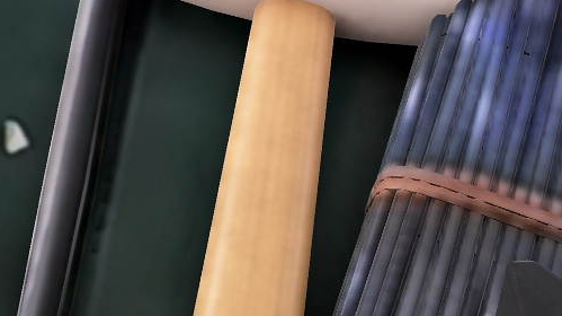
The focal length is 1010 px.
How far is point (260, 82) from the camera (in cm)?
24.4
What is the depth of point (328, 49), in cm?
25.1
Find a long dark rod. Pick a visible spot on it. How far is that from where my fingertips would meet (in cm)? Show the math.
Where the fingertips would meet: at (147, 311), depth ~ 11.0 cm
Long dark rod: at (39, 297), depth ~ 23.9 cm
Forward = object depth - fingertip depth = 23.9 - 11.0 = 12.9 cm
Right of the fingertips ~ -2.8 cm
Down from the fingertips ~ 2.9 cm
Distance = sqrt(forward**2 + right**2 + down**2) = sqrt(12.9**2 + (-2.8)**2 + 2.9**2) = 13.5 cm
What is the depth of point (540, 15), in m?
0.250
